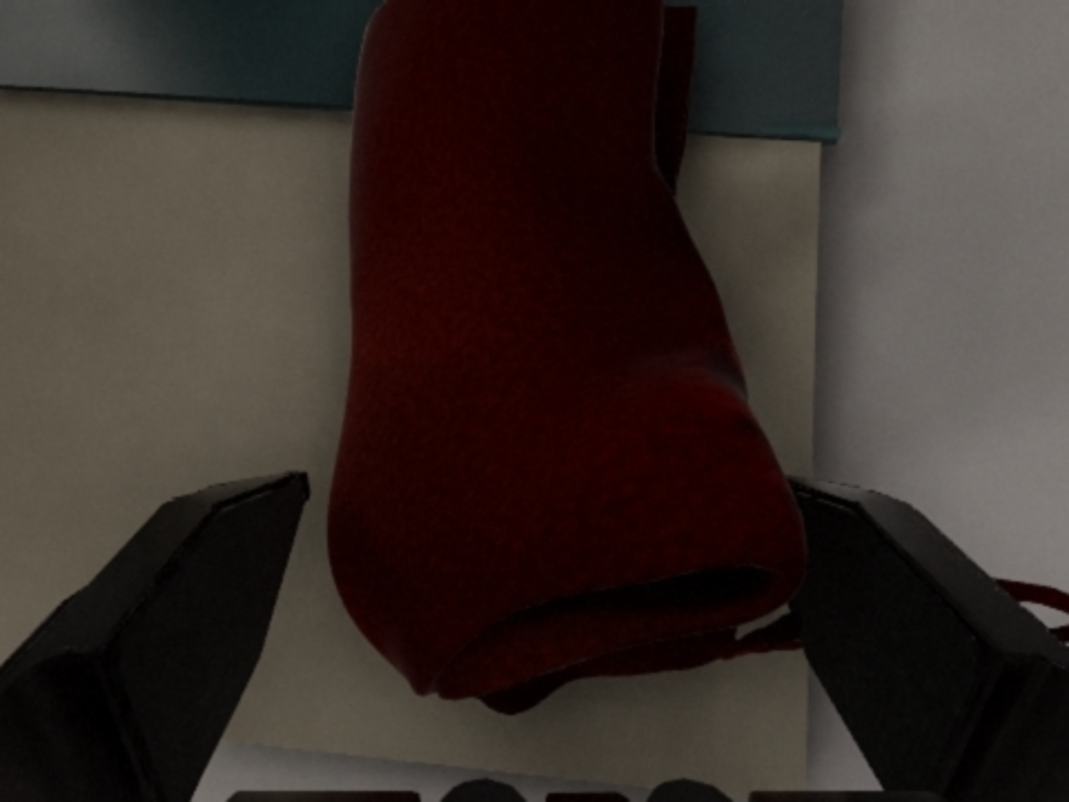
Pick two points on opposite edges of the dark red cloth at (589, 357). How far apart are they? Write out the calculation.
Actual size ~ 7.2 cm
Edge pixels: (350, 357), (738, 357)
Apparent size = 738 - 350 = 388 px
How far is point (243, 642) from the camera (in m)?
0.084
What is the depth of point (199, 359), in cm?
13.5
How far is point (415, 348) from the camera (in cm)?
10.6
